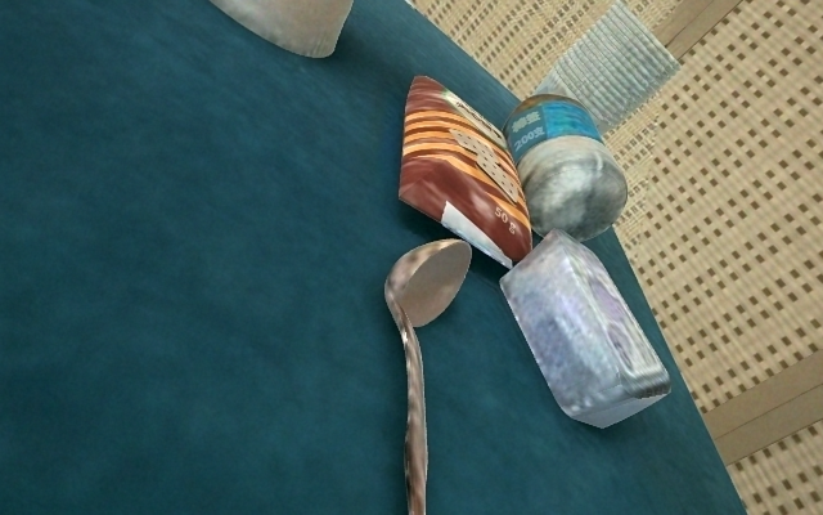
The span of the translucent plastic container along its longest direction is 9.5 centimetres.
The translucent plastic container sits 25.2 centimetres from the camera.
